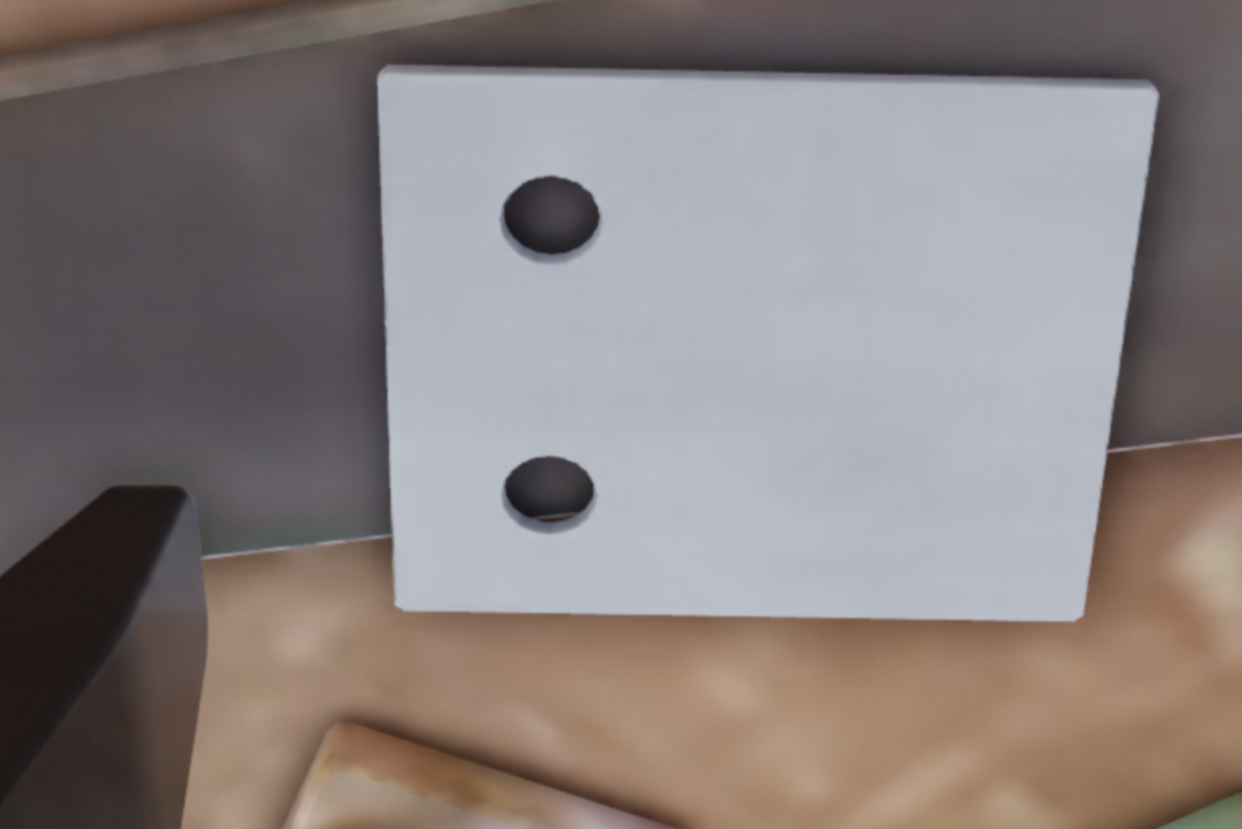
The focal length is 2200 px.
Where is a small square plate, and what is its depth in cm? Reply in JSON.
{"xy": [920, 286], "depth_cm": 12.5}
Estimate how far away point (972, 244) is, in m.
0.124
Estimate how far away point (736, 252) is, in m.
0.124
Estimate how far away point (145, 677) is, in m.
0.099
